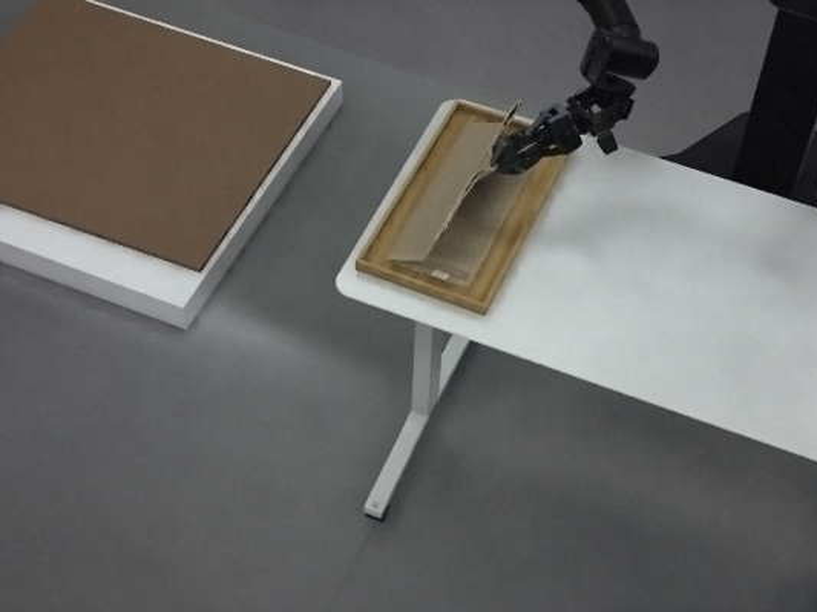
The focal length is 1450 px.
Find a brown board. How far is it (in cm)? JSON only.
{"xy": [203, 111], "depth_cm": 386.9}
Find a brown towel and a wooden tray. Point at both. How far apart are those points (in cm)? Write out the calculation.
Brown towel: at (442, 244), depth ≈ 272.3 cm
Wooden tray: at (512, 226), depth ≈ 277.7 cm
Difference across the image ≈ 13.8 cm
Depth difference = 277.7 - 272.3 = 5.4 cm
Total distance = √(difference across the image² + depth difference²) = √(13.8² + 5.4²) = 14.8 cm
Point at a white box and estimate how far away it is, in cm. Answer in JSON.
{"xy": [173, 302], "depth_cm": 348.9}
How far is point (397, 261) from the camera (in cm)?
269.5
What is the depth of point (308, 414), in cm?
342.6
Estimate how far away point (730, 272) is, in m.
2.751
